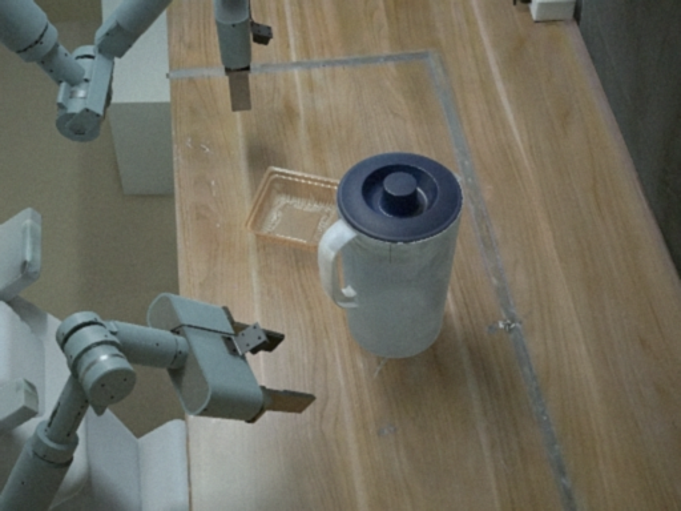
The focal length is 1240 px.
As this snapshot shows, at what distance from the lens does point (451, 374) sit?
1716mm

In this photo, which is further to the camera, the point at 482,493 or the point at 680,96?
the point at 680,96

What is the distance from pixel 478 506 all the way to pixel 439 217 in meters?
0.372

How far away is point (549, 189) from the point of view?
6.405ft

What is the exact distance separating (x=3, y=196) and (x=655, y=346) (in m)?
1.954

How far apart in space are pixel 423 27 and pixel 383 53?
0.342 feet

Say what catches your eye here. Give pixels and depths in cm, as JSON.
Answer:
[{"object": "pitcher", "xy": [383, 277], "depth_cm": 158.4}]

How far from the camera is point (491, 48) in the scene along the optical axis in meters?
2.184

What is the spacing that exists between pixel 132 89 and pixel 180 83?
86.4 cm

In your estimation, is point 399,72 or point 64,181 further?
point 64,181

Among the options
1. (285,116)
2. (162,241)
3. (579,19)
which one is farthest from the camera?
(162,241)

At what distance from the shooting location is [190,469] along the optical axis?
5.308ft

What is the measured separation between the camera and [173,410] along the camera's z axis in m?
2.728

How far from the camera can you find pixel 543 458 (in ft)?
5.331

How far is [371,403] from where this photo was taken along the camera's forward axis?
5.526ft

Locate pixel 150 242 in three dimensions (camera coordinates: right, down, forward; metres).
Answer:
(-0.469, -0.031, 3.059)

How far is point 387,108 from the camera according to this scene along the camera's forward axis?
6.829 feet

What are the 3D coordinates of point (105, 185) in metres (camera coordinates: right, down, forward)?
(-0.606, -0.180, 3.192)
